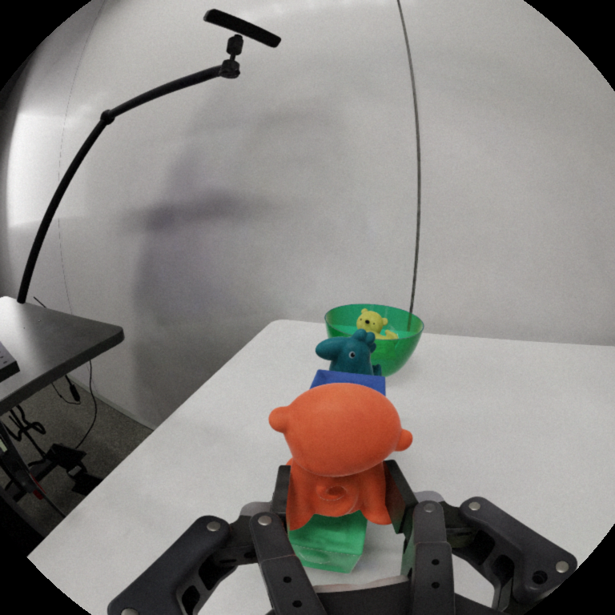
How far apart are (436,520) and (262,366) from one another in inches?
14.32

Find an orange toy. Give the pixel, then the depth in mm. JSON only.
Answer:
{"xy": [347, 441], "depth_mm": 86}

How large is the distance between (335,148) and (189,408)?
0.537 metres

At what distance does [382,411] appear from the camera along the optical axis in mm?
94

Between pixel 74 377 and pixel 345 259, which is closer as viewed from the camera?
pixel 345 259

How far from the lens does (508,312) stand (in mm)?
466

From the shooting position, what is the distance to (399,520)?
0.080 m

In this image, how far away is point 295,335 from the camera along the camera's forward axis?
20.72 inches

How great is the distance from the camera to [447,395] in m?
0.318

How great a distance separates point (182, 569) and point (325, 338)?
0.477 metres

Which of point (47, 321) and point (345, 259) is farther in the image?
point (345, 259)

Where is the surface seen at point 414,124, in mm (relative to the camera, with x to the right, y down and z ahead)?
(219, -376, 407)

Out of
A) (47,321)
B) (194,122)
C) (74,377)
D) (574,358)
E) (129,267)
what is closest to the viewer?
(47,321)

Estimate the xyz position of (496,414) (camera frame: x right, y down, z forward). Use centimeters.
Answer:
(25.3, 14.4, 26.3)

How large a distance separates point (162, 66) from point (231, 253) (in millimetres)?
707

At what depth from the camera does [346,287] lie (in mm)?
555

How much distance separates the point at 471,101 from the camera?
349 mm

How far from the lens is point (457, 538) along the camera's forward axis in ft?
0.198
